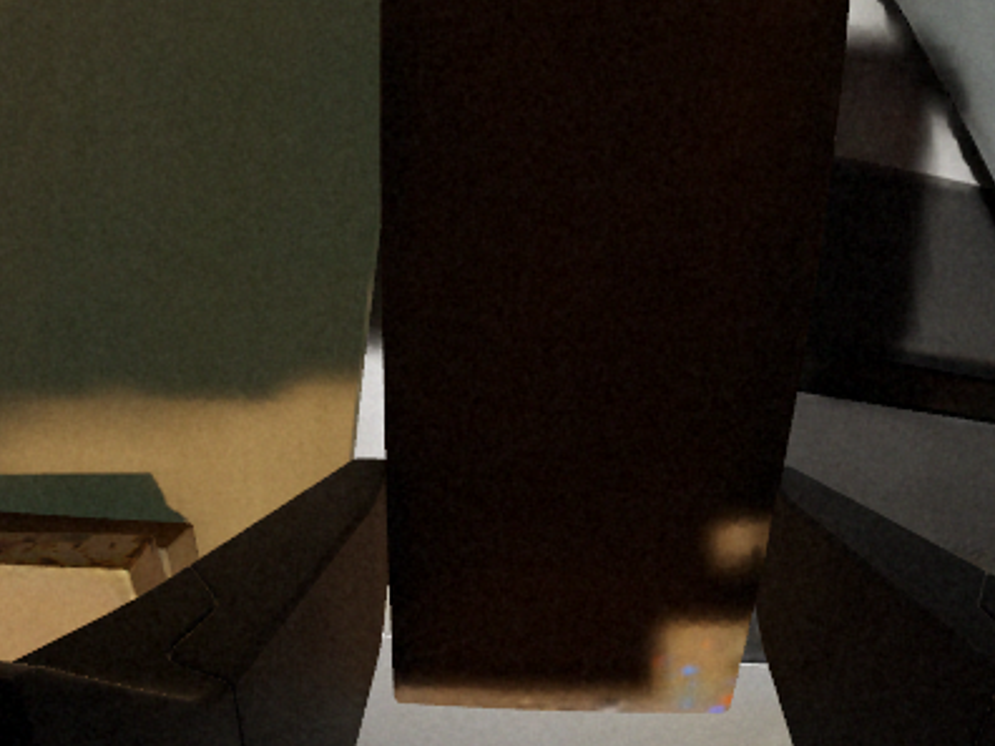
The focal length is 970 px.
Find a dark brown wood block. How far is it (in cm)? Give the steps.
Location: (559, 244)
Opposite edges: (382, 277), (813, 290)
Size in pixels = sqrt((813 - 382)^2 + (290 - 277)^2) = 431 px
Actual size: about 4.1 cm
Distance from the camera = focal length * actual size / size in pixels = 970 * 4.1 / 431 = 9.2 cm
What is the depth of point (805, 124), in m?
0.084
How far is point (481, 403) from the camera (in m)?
0.095
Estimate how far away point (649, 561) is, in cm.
10.0
